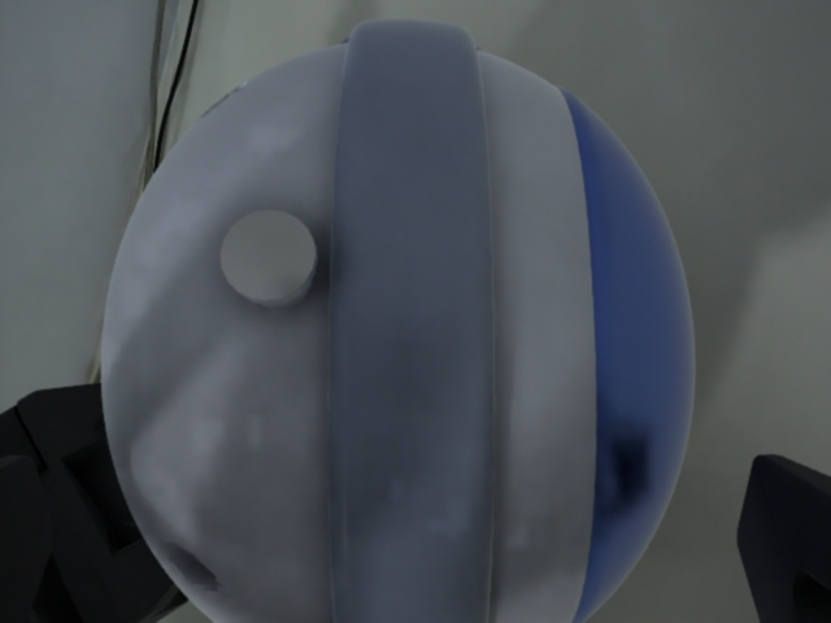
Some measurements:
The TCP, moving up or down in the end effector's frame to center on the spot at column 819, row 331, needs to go 2.2cm down.
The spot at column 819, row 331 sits 13.5cm from the gripper's fingertips.
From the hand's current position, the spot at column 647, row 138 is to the right.
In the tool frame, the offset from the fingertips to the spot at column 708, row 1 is 8.8cm to the right, 4.6cm up and 16.6cm forward.
